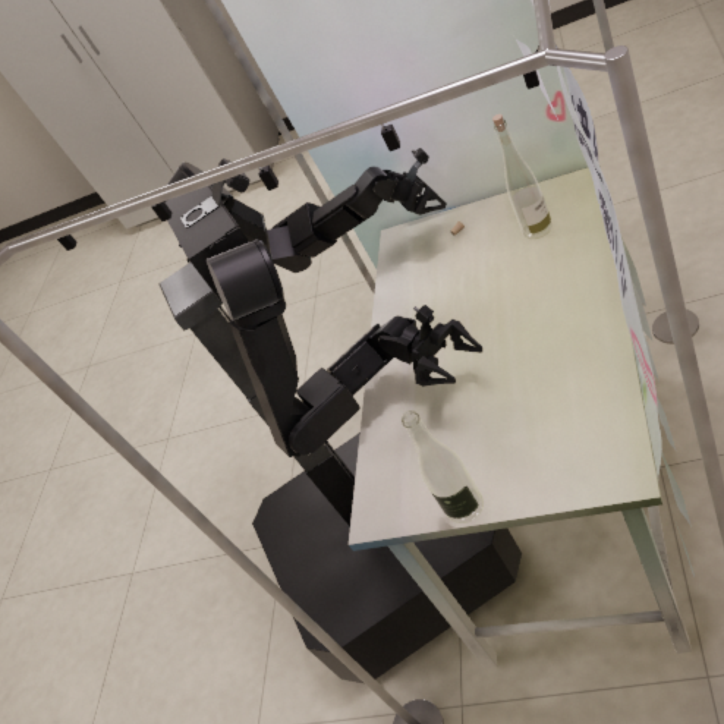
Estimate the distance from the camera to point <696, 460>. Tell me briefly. Roughly 7.5 feet from the viewpoint.
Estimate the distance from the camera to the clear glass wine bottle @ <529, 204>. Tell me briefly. Roughly 6.3 feet from the viewpoint.
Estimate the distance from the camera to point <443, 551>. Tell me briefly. Roughly 7.0 feet from the viewpoint.
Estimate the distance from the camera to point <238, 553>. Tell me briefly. Roughly 4.9 feet from the viewpoint.
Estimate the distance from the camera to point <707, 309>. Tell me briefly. Roughly 8.5 feet from the viewpoint.
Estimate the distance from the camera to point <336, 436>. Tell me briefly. Roughly 9.6 feet from the viewpoint.
